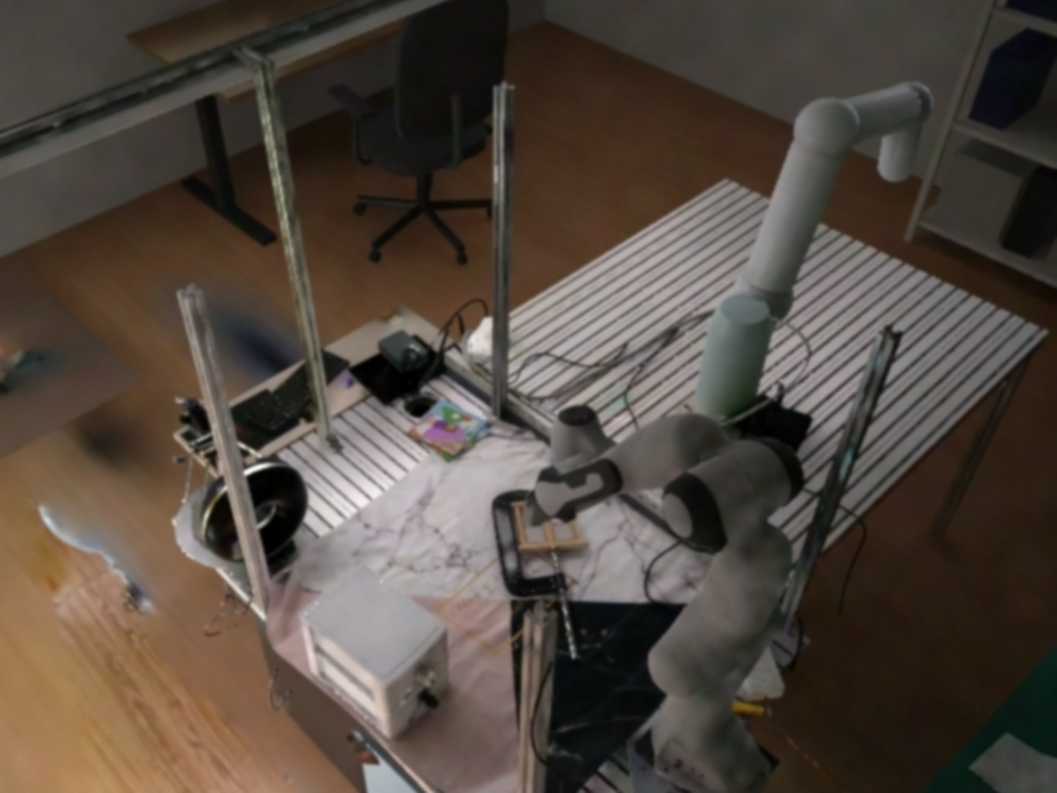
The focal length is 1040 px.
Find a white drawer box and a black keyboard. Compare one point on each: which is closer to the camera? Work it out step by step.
White drawer box: pixel (398, 682), depth ≈ 189.8 cm
Black keyboard: pixel (262, 414), depth ≈ 263.0 cm
Depths: 189.8 < 263.0
Answer: white drawer box
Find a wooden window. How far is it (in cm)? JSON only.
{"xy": [565, 536], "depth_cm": 234.7}
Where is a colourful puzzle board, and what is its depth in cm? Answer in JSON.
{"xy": [448, 422], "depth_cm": 260.6}
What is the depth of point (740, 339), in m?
2.196
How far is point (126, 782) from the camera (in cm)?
275.1
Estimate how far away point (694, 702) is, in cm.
177.0
